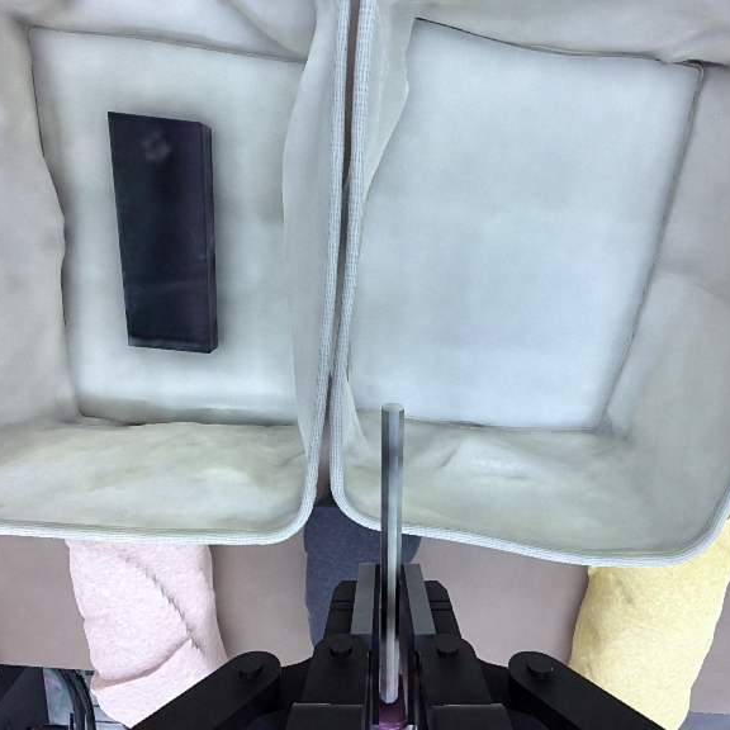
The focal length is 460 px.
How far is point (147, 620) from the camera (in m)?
0.337
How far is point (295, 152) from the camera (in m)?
0.232
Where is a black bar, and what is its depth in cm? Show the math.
Position in the image: (166, 148)
Edges: (159, 118), (168, 349)
Size in the image = √((168 − 159)² + (349 − 118)²) = 231 px
Real size ≈ 15.1 cm
Depth = focal length × real size ÷ size in the image = 460 × 15.1 ÷ 231 = 30.1 cm
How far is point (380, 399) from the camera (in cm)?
36.7
